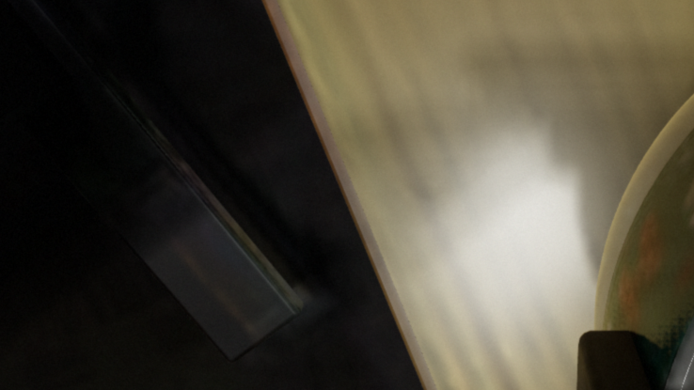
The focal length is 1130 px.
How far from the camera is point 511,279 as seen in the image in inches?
9.68

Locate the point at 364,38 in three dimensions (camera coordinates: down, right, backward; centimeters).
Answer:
(-3.3, 0.4, -23.6)

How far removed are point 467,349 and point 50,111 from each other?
28.51 inches

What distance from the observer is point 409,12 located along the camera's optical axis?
233 mm

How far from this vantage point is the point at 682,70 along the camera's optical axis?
22.9cm

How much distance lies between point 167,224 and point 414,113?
2.345 feet

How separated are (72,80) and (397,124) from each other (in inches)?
27.99

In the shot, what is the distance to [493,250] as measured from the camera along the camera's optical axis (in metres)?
0.244

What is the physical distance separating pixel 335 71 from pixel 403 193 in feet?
0.098

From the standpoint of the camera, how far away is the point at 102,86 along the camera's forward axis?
0.908 metres

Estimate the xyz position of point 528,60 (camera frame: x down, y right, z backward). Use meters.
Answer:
(-0.028, 0.038, -0.233)

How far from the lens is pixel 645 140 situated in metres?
0.234

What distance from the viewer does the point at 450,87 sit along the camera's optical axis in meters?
0.236

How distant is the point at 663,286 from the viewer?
153mm

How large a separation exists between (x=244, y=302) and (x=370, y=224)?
0.710m

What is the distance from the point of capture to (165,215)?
93.2 centimetres

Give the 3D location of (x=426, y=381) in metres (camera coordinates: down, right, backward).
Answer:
(0.042, 0.018, -0.255)

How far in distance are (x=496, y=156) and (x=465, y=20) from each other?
0.029 meters
